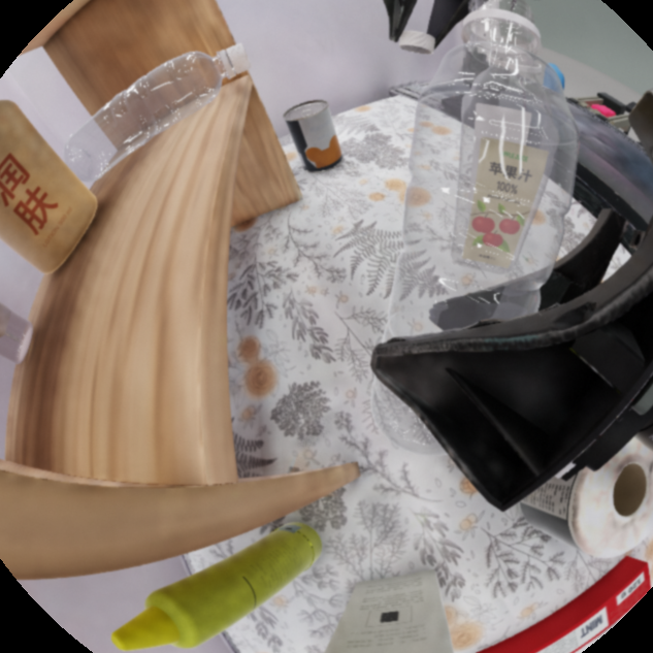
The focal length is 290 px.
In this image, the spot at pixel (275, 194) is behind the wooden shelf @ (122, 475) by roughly 333 mm.
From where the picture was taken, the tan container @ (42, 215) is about 109 mm away.
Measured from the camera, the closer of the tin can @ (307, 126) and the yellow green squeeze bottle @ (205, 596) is the yellow green squeeze bottle.
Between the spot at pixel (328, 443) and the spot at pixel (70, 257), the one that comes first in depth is the spot at pixel (70, 257).
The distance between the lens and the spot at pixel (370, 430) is 252 mm.
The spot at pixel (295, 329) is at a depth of 318 mm.
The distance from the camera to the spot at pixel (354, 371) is 280 mm.
